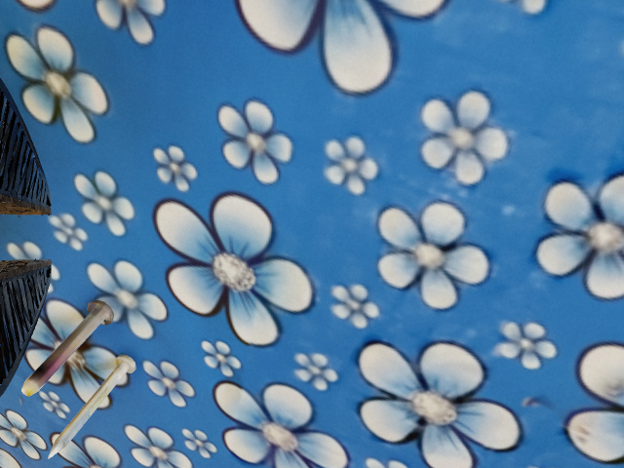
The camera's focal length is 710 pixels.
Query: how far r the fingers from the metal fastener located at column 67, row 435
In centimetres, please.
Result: ~9.6 cm
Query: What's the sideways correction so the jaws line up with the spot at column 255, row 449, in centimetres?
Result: right: 4.5 cm
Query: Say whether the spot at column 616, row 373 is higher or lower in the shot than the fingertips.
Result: lower
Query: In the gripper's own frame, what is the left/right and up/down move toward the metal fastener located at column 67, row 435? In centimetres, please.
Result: left: 1.7 cm, down: 7.2 cm
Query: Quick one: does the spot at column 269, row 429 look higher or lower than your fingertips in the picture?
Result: lower
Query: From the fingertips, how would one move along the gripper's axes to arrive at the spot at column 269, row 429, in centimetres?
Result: right: 5.3 cm, down: 7.6 cm, forward: 8.9 cm
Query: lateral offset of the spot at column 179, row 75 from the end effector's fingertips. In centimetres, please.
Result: right: 3.9 cm
